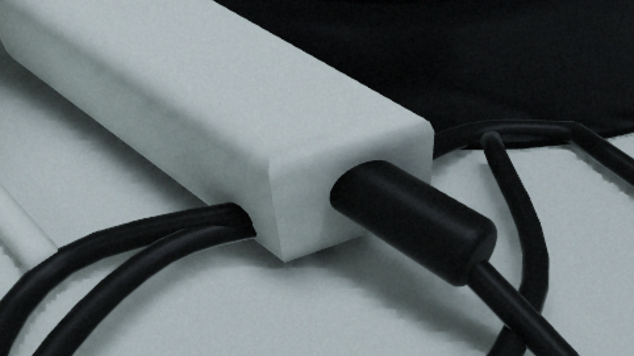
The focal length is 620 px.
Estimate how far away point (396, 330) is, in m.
0.104
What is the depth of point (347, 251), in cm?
11.8
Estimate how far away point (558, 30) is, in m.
0.187
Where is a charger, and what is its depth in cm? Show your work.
Position in the image: (53, 7)
Endpoints: (153, 163), (236, 14)
Apparent span = √((236 − 153)² + (163 − 14)²) = 171 px
Physical span ≈ 3.4 cm
Depth = focal length × physical span / apparent span = 620 × 3.4 / 171 = 12.3 cm
